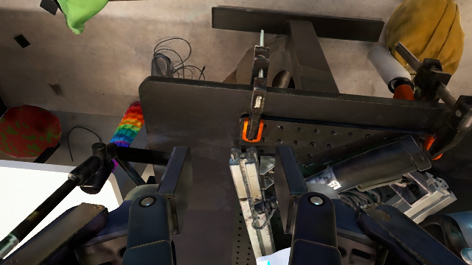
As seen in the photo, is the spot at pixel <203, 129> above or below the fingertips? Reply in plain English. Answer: In the photo, the spot at pixel <203, 129> is above the fingertips.
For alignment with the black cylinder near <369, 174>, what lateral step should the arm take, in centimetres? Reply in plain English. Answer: To be in line with the black cylinder near <369, 174>, the fingertips should slide 19.1 cm right.
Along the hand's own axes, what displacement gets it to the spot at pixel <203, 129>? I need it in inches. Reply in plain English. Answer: The fingertips will meet the spot at pixel <203, 129> after a gripper-frame move of 2.0 in left, 4.6 in down and 11.2 in forward.
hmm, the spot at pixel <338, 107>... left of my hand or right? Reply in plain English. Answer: Relative to my fingers, the spot at pixel <338, 107> is on my right.
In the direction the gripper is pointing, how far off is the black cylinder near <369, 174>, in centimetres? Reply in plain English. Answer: Looking down the gripper's axis, the fingertips are behind the black cylinder near <369, 174> by 20.8 cm.
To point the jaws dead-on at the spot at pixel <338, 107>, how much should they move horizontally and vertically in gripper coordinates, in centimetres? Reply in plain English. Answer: The alignment correction needed for the spot at pixel <338, 107> in the tool frame is 14.8 cm right and 6.8 cm down.
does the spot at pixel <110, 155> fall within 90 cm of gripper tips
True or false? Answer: True.
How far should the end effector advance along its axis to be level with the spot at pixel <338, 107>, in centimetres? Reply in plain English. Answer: To be level with the spot at pixel <338, 107>, the gripper must still advance 25.4 cm.
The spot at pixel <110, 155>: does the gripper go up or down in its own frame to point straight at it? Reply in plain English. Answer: In the end effector's frame, pointing straight at the spot at pixel <110, 155> requires the gripper to move down.
